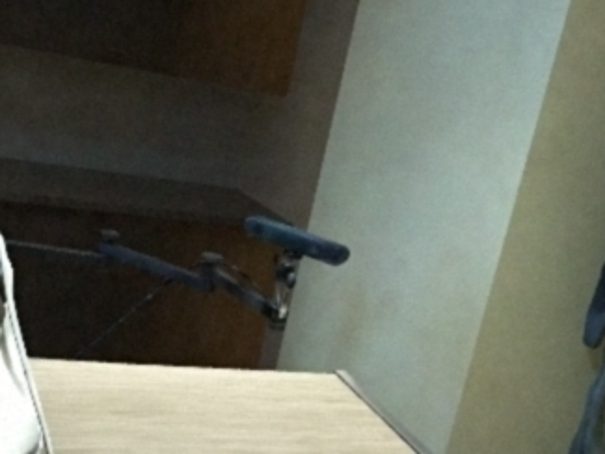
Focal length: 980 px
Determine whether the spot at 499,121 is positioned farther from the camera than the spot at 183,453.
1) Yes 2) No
1) Yes
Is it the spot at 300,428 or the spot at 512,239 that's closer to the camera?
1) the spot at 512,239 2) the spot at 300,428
2) the spot at 300,428
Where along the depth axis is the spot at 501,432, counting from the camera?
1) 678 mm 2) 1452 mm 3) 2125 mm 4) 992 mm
3) 2125 mm
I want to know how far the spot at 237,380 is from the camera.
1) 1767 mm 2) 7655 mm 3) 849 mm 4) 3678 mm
3) 849 mm
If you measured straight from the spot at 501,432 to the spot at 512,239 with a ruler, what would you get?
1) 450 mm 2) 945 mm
1) 450 mm
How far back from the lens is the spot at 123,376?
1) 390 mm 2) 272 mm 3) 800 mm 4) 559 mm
3) 800 mm
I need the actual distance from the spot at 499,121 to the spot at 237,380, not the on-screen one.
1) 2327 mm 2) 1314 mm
2) 1314 mm
